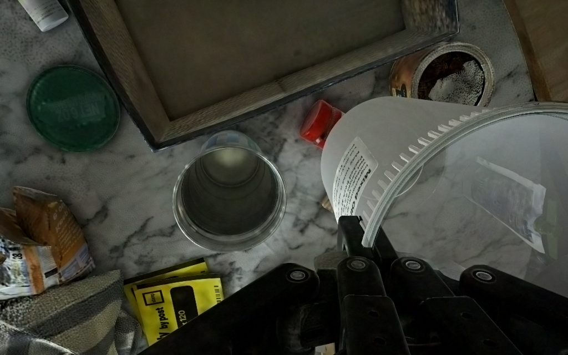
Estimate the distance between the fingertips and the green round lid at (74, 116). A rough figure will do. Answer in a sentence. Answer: Distance is 37 cm.
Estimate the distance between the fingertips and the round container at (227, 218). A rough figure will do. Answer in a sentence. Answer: Distance is 26 cm.
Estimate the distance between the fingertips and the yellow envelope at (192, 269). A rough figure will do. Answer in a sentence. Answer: Distance is 38 cm.
